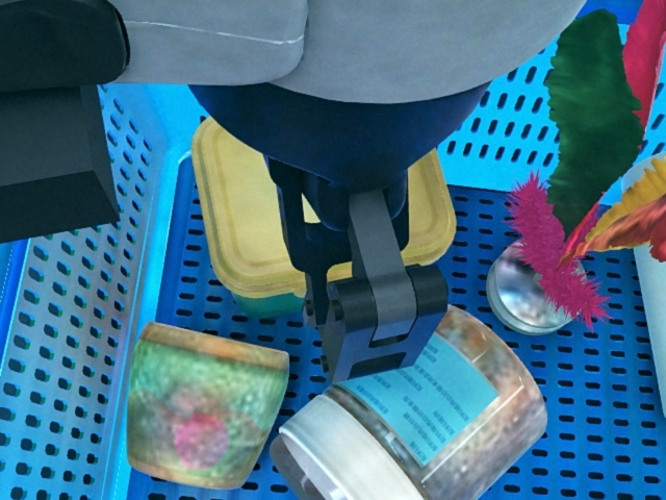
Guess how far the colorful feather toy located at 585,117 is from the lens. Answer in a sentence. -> It's about 223 mm away.
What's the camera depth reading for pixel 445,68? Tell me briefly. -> 114 mm, roughly.
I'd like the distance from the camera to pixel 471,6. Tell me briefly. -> Close to 99 mm.
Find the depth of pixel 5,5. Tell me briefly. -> Roughly 94 mm from the viewpoint.
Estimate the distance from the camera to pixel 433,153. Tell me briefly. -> Approximately 297 mm.
